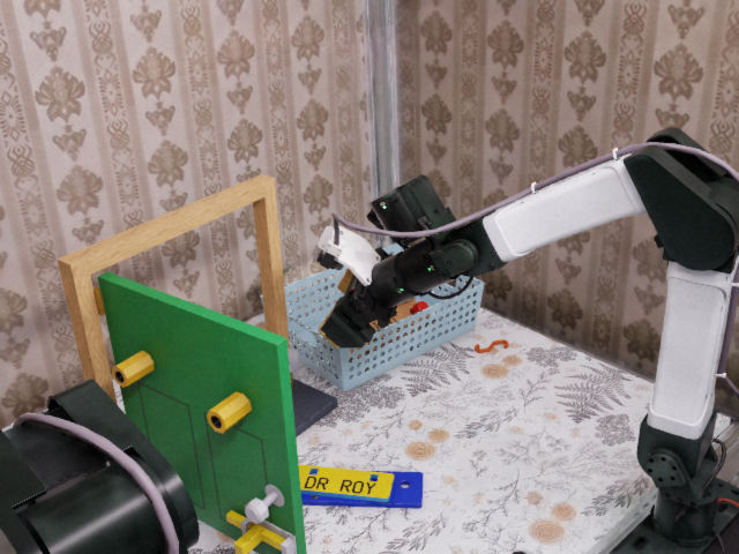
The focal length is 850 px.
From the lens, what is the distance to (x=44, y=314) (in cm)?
119.9

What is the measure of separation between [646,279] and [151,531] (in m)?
0.966

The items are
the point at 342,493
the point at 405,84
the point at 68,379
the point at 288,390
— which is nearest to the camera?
the point at 288,390

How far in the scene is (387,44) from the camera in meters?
1.457

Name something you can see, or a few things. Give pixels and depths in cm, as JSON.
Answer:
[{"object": "sign", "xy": [398, 494], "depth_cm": 102.5}, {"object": "yellow hexagonal tube", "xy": [218, 418], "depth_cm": 80.1}, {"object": "roy plate", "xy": [356, 479], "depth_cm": 104.1}]

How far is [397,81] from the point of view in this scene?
1.485 m

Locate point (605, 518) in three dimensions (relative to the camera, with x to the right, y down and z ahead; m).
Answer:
(0.274, 0.281, 0.987)

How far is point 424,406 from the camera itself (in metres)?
1.193

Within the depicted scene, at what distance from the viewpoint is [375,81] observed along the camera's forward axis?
1472 millimetres

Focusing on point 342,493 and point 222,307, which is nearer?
point 342,493

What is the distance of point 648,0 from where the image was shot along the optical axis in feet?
3.618

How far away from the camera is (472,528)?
0.981 m

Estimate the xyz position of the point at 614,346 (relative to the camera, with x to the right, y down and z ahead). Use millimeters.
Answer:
(386, 110, 1337)

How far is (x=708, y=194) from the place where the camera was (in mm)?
756

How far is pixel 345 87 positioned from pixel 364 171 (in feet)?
0.546

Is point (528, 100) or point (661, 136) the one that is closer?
point (661, 136)

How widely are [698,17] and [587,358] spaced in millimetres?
508

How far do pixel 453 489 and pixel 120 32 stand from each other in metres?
0.745
